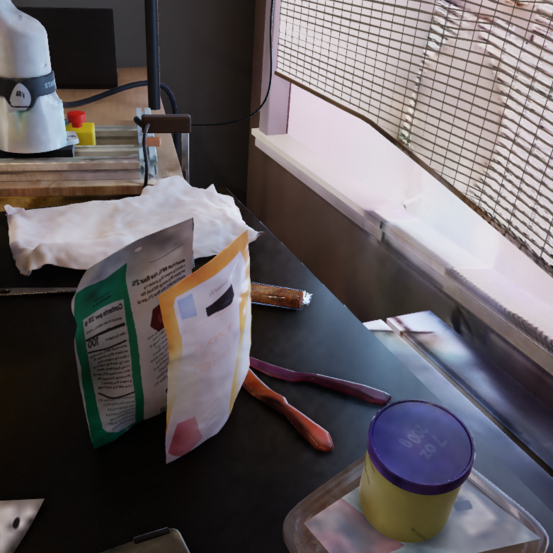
[request] Determine whether the orange plastic knife @ (258, 391) is positioned at a distance of less than 60 inches from the camera.
[reply] yes
[request] How far apart are the orange plastic knife @ (258, 391) and the purple plastic knife @ (335, 384) in real space, point to point?
[reply] I'd say 4 inches.
[request] Estimate the distance between the camera and the white orange snack pouch @ (213, 294).
[reply] 23 inches, roughly.
